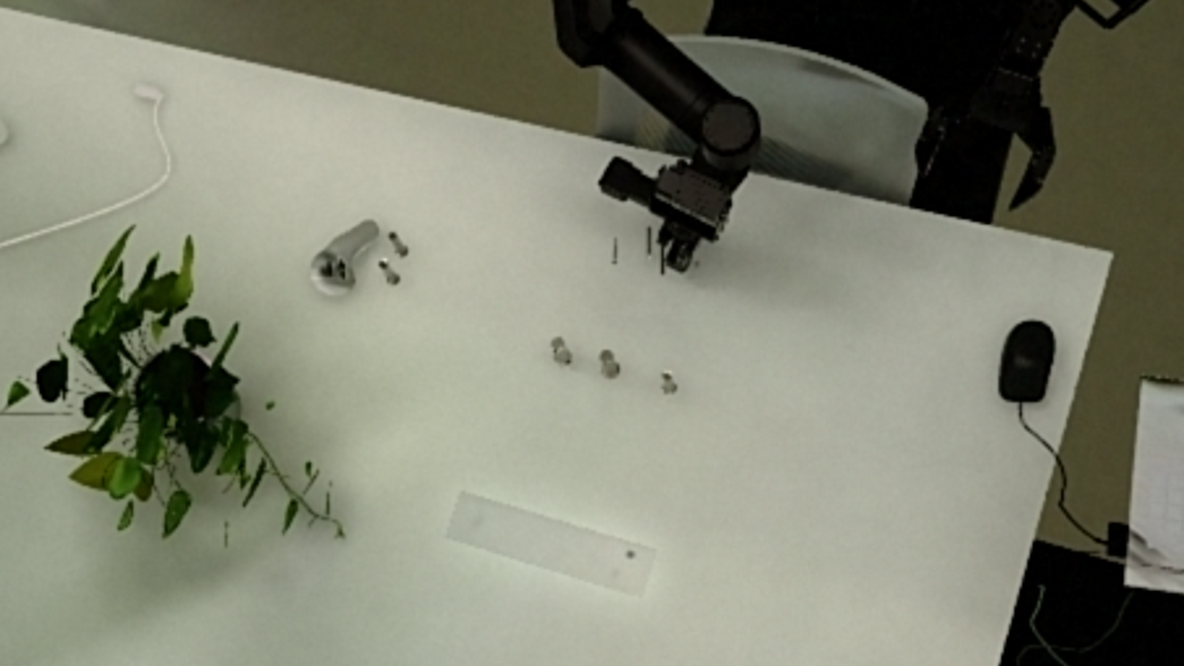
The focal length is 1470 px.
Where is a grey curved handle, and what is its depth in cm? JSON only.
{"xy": [343, 249], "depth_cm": 219.0}
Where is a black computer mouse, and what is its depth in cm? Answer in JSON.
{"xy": [1036, 364], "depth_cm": 194.3}
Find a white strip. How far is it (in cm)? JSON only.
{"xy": [513, 528], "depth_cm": 207.6}
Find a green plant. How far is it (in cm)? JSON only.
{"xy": [168, 408], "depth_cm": 210.1}
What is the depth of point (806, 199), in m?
2.10
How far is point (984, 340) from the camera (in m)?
2.00
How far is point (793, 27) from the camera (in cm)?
268.3
